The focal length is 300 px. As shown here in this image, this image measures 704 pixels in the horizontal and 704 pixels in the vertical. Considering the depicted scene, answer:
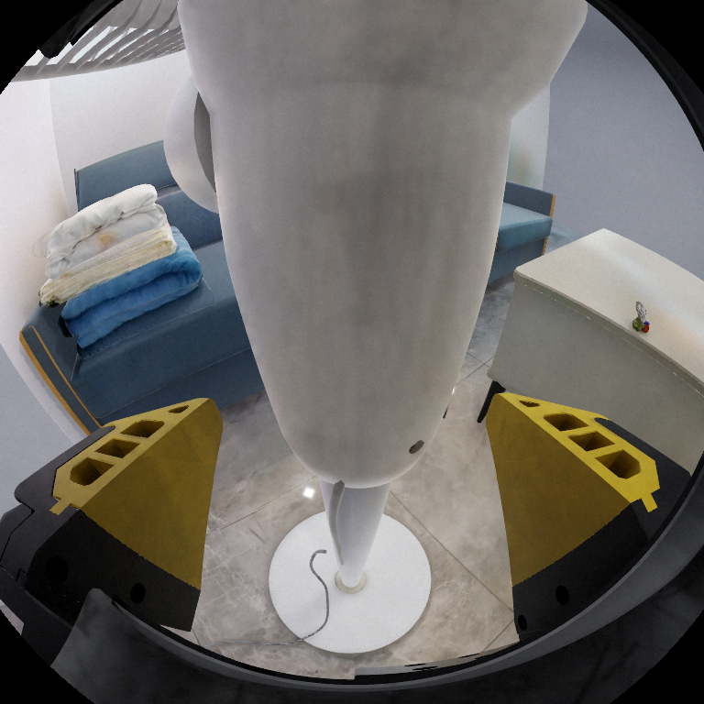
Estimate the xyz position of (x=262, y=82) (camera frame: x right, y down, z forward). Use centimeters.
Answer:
(-1.2, -3.7, 2.8)

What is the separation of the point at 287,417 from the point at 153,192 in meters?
0.664

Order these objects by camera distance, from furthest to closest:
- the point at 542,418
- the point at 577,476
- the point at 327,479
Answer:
1. the point at 327,479
2. the point at 542,418
3. the point at 577,476

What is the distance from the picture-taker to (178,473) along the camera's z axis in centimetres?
6.9

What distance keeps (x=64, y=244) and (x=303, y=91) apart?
2.411 ft

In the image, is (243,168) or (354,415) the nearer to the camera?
(243,168)

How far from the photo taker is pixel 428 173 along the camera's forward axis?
3.4cm

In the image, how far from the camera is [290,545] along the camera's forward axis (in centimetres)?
56.8

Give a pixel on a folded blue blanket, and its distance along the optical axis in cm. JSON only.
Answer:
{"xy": [173, 279], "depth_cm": 55.9}

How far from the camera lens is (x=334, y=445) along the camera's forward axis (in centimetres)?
7.4

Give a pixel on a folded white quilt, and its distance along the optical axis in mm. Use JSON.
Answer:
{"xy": [114, 213], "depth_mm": 436}

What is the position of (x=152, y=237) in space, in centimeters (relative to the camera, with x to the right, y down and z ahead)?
(-43.7, -25.0, 52.5)

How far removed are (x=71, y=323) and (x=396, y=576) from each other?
88.0 centimetres

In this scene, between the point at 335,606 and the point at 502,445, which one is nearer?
the point at 502,445

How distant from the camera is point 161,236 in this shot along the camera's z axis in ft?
1.756

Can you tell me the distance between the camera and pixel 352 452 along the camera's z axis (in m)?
0.075

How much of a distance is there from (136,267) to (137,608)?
0.695m

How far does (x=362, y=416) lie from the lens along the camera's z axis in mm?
64

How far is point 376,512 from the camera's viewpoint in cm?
14.8

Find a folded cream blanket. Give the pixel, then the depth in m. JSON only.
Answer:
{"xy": [137, 247], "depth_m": 0.510}
